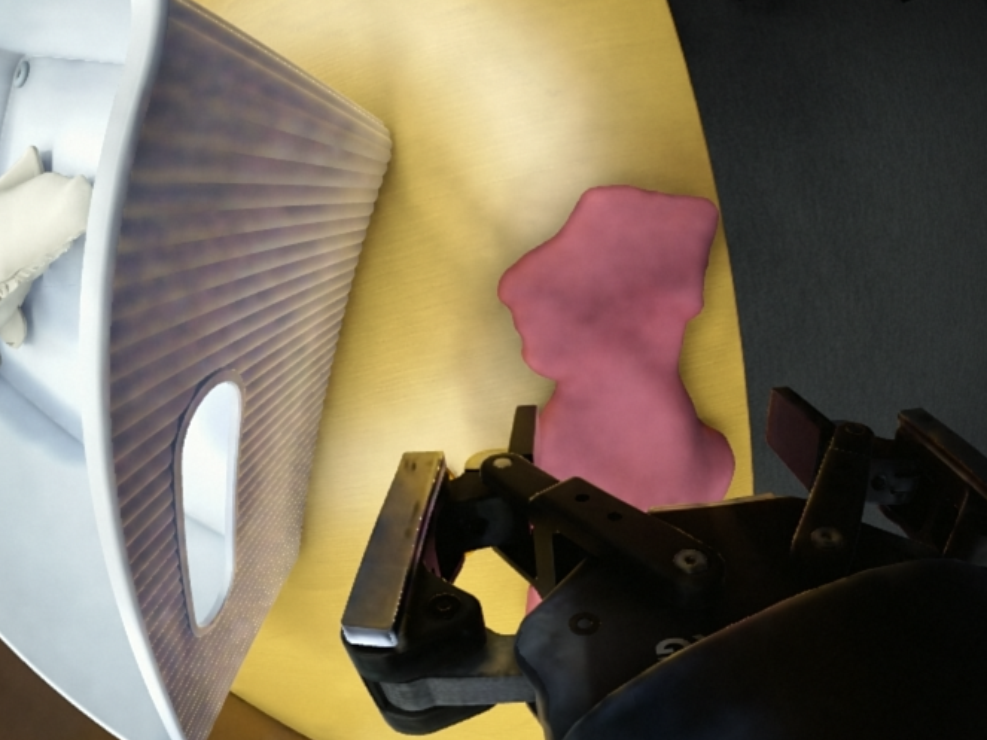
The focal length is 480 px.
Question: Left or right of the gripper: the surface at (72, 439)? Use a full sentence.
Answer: Measured against the claw, the surface at (72, 439) lies left.

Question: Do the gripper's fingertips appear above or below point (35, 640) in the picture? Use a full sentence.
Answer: In the picture, the gripper's fingertips are above point (35, 640).

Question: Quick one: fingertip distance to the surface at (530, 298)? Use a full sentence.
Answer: The Euclidean distance from the gripper fingertips to the surface at (530, 298) is 6.6 cm.

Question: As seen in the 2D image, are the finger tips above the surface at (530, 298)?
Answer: No.

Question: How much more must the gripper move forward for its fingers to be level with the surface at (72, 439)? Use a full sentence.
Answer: The remaining forward travel before the fingers are even with the surface at (72, 439) is 3.9 cm.

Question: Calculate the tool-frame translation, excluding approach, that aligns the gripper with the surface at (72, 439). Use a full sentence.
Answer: To center the surface at (72, 439) on the tool axis, the gripper moves 39.4 cm left and 6.2 cm down.

